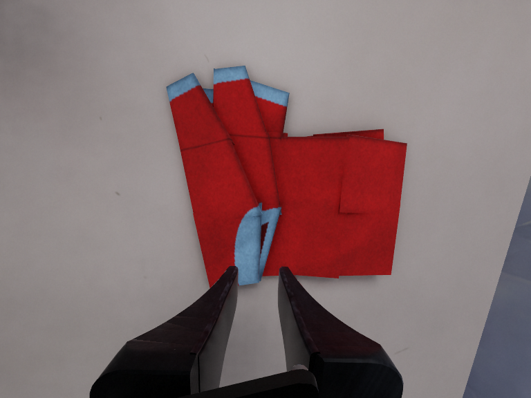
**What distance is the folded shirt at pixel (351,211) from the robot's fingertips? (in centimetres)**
13.0 centimetres

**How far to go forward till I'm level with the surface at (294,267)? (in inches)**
3.2 inches

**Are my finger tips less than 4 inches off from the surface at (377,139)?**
no

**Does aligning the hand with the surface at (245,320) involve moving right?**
no

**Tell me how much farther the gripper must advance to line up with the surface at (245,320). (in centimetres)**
8.4 centimetres

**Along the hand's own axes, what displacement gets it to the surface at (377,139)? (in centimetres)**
12.7 centimetres right; 10.1 centimetres up; 9.3 centimetres forward

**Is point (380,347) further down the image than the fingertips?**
yes

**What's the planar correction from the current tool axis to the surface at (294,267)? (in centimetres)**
4.0 centimetres right; 4.4 centimetres down

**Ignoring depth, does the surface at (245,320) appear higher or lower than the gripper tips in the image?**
lower

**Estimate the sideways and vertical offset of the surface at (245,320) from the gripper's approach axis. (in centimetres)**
2.0 centimetres left; 11.9 centimetres down

